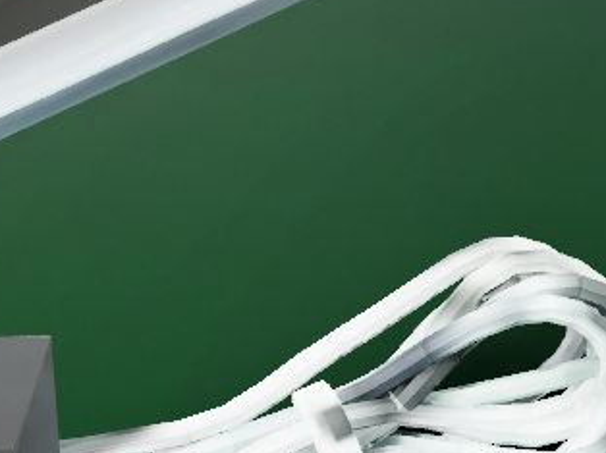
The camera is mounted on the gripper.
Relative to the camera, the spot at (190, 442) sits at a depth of 22.4 centimeters.
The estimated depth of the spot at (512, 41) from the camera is 34.2 centimeters.
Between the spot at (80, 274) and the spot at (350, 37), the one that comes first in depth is the spot at (80, 274).
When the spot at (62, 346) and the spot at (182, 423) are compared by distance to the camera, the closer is the spot at (182, 423).
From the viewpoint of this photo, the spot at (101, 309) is 30.2 centimeters away.
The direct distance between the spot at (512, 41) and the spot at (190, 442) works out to 15.4 centimeters.
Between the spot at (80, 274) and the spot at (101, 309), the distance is 1.5 centimeters.
